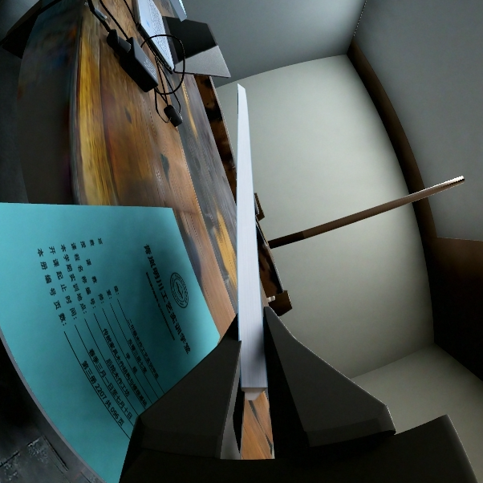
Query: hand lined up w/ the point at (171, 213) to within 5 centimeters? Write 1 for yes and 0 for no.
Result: 0
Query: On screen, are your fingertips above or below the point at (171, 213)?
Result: In the shot, the fingertips are below the point at (171, 213).
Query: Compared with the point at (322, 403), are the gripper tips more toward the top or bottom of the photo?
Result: The gripper tips are closer to the top edge than the point at (322, 403).
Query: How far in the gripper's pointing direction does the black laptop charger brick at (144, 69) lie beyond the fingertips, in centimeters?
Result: 30.0 centimeters from the fingertips.
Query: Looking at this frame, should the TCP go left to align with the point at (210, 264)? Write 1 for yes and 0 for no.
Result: 1
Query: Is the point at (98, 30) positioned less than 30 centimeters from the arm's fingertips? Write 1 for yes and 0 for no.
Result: 0
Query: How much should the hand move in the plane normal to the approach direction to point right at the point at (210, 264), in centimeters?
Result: The in-plane displacement from the gripper axis to the point at (210, 264) amounts to 7.3 centimeters to the left and 16.4 centimeters down.
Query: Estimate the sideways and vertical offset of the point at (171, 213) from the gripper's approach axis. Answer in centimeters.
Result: To center the point at (171, 213) on the tool axis, the gripper moves 11.2 centimeters to the left and 3.0 centimeters down.
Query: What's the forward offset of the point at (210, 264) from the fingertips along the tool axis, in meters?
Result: 0.322 meters more.
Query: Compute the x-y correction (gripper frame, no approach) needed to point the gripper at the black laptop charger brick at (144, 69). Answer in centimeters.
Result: The in-plane displacement from the gripper axis to the black laptop charger brick at (144, 69) amounts to 16.5 centimeters to the left and 19.4 centimeters up.
